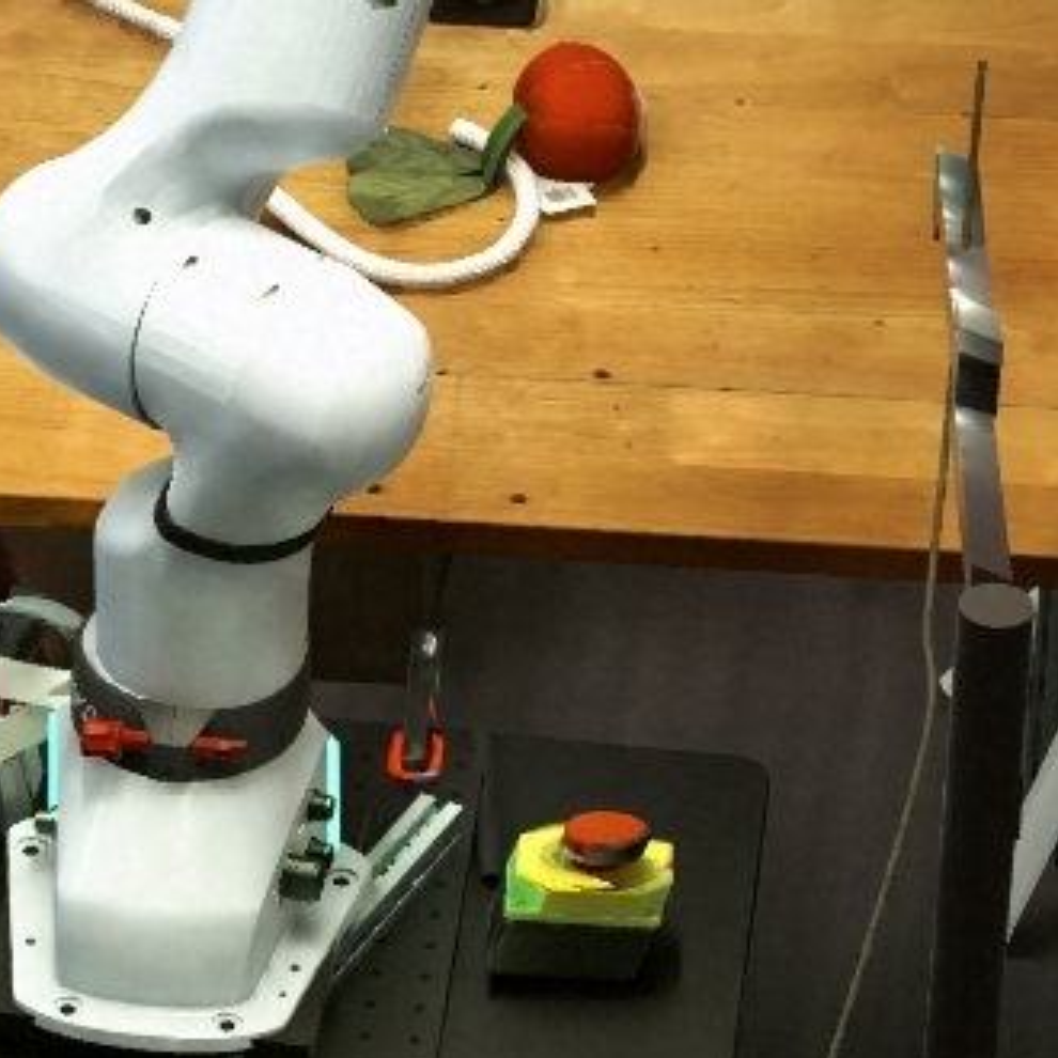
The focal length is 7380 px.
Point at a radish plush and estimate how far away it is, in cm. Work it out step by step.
Pixel: (569, 145)
Endpoints: (370, 224), (637, 92)
Span in pixels = √((637 - 370)² + (224 - 92)²) = 298 px
Actual span ≈ 17.6 cm
Distance from the camera = focal length · actual span / span in pixels = 7380 · 17.6 / 298 = 435.9 cm
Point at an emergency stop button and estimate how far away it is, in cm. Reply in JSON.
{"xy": [613, 902], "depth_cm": 375.2}
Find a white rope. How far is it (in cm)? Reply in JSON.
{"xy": [306, 229], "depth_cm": 423.9}
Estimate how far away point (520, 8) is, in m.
4.459
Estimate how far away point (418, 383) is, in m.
3.538
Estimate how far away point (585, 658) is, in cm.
544.0
